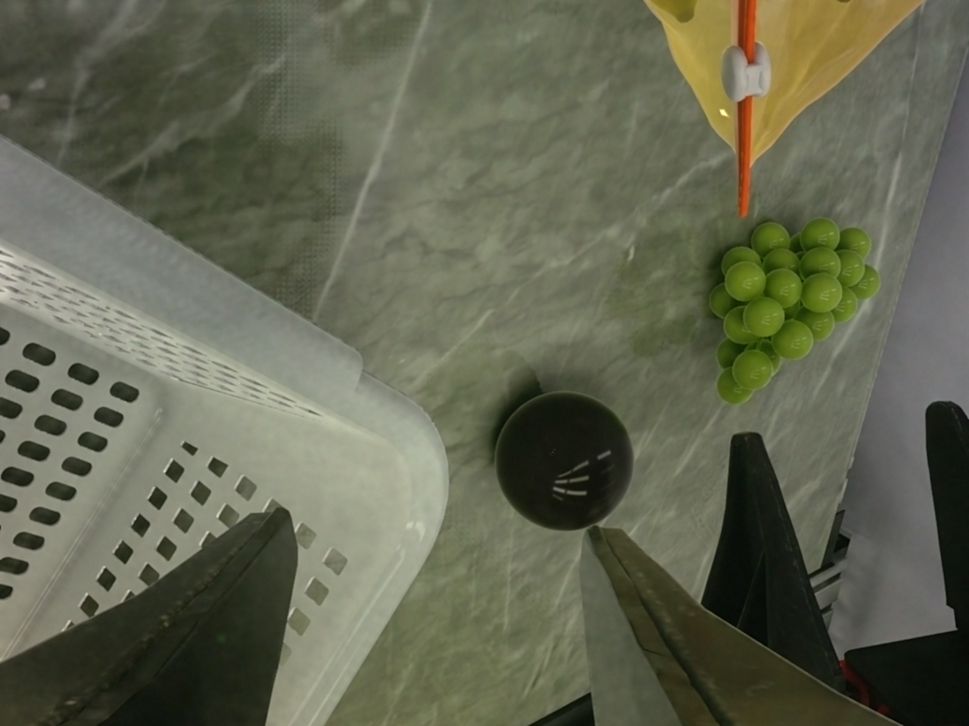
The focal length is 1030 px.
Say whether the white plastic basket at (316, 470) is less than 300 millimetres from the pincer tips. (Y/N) Y
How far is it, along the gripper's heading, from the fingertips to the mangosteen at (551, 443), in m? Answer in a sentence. In the pointing direction, the distance still to close between the jaws and the mangosteen at (551, 443) is 0.190 metres.
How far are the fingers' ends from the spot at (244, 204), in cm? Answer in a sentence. The spot at (244, 204) sits 22.6 centimetres from the gripper's fingertips.
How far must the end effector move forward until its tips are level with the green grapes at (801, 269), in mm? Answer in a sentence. Along the tool axis, the green grapes at (801, 269) sits beyond the tool tip by 304 millimetres.
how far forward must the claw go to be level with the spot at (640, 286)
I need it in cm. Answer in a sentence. Measured along the approach axis, the fingertips are short of the spot at (640, 286) by 28.4 centimetres.
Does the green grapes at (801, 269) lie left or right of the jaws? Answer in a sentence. To bring the tool in line with the green grapes at (801, 269), nudge it right.
